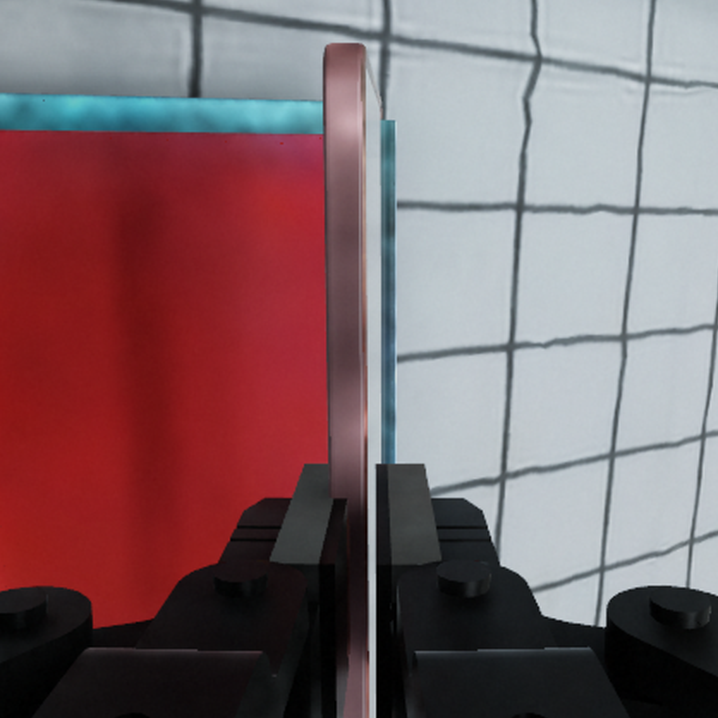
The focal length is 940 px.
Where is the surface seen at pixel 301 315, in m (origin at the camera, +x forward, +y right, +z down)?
(0.185, -0.011, -0.009)

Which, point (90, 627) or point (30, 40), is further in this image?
point (30, 40)

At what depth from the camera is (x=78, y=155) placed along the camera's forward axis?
16.8 cm

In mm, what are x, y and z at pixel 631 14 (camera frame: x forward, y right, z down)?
(265, 78, -98)

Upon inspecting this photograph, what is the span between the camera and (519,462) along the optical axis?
0.27 m

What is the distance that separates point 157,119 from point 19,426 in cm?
6.2

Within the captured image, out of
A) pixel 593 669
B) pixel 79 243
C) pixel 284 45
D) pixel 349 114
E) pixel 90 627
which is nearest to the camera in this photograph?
pixel 593 669

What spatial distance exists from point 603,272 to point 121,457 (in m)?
0.16

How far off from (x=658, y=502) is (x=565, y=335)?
79mm

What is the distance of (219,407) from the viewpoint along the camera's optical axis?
183 mm

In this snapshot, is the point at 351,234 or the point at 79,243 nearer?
the point at 351,234

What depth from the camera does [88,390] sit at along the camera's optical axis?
17.6cm

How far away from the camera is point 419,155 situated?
231mm

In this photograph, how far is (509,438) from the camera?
10.45 inches

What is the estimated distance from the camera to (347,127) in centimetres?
10.3

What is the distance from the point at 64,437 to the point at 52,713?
125mm

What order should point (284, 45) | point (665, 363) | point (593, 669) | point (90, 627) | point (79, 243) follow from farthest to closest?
1. point (665, 363)
2. point (284, 45)
3. point (79, 243)
4. point (90, 627)
5. point (593, 669)

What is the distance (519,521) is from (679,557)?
0.280 ft

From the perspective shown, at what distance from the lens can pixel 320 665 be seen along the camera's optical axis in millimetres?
94

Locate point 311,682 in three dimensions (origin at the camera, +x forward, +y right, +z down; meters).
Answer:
(0.087, -0.004, 0.030)

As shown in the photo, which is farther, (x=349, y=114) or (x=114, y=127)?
(x=114, y=127)

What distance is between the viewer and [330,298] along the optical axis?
107 millimetres

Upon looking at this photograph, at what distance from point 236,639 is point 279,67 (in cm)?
15.6
